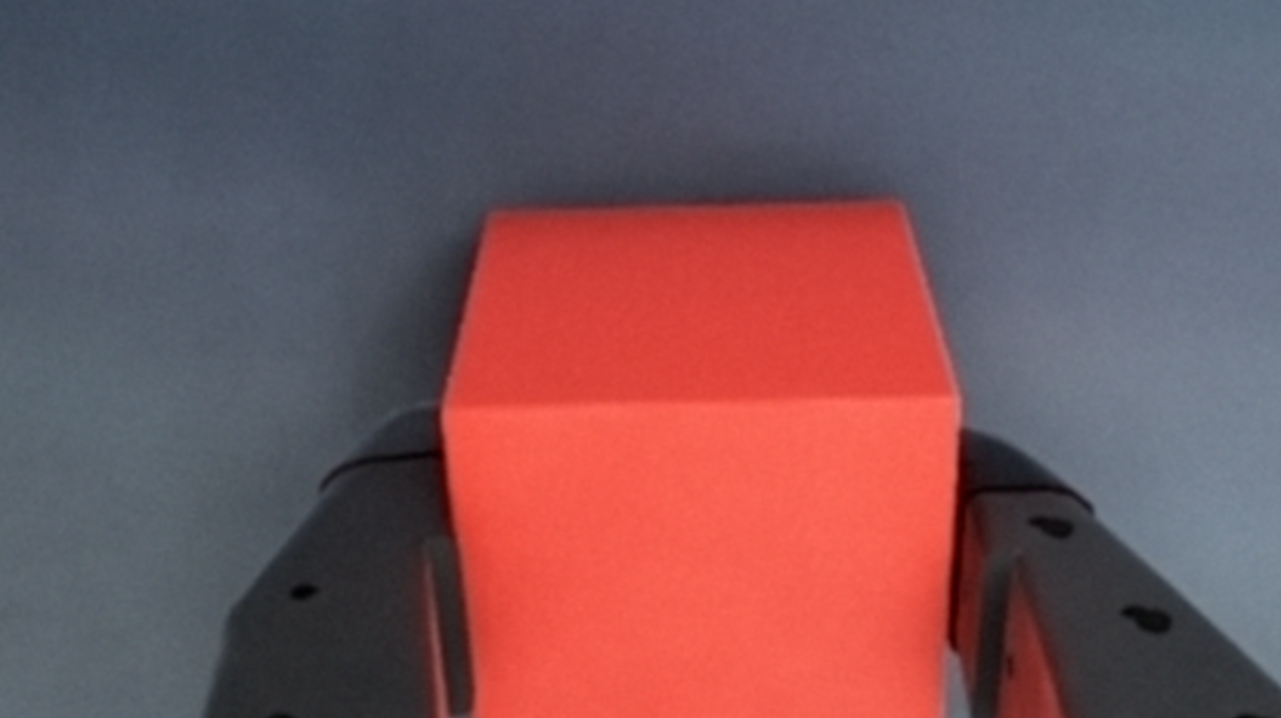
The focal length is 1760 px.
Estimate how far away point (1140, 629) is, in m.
0.095
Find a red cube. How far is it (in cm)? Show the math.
Position in the image: (635, 530)
Edges: (452, 508), (952, 495)
Size in pixels = sqrt((952 - 452)^2 + (508 - 495)^2) = 500 px
Physical size: about 3.0 cm
Distance = focal length * physical size / size in pixels = 1760 * 3.0 / 500 = 10.6 cm
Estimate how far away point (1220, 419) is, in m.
0.135
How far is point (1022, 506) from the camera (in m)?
0.107
